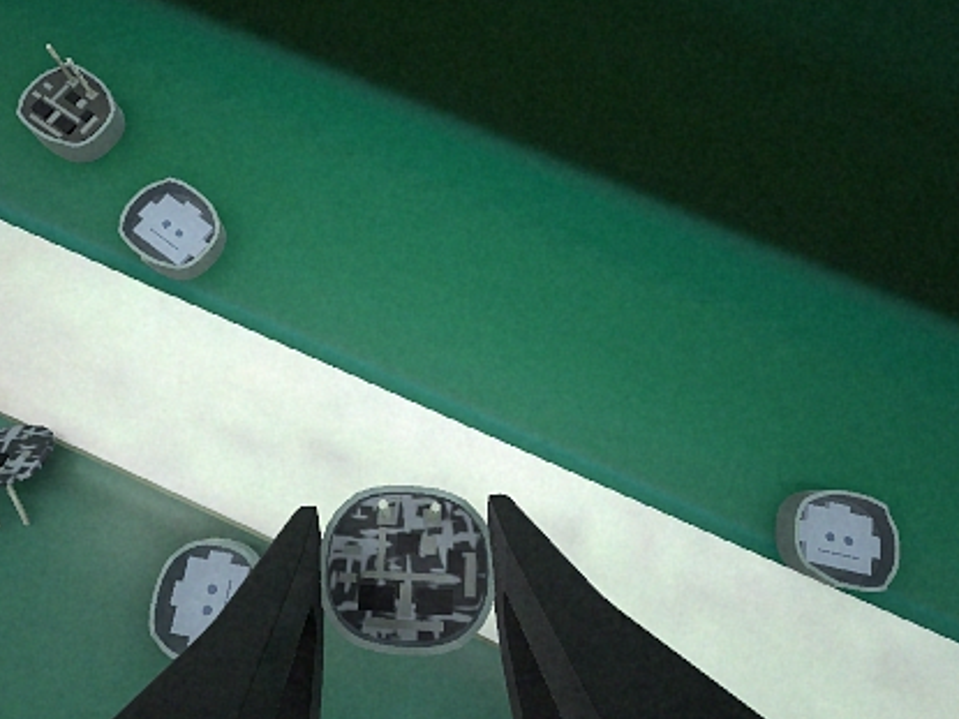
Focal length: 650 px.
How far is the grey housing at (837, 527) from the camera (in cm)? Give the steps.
Actual span ≈ 2.6 cm
Opposite edges: (837, 490), (837, 587)
Span in pixels = 587 − 490 = 97 px
Depth = focal length × actual span / span in pixels = 650 × 2.6 / 97 = 17.4 cm
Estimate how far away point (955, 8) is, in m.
0.239
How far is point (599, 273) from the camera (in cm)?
20.6
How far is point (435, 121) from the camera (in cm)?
21.8
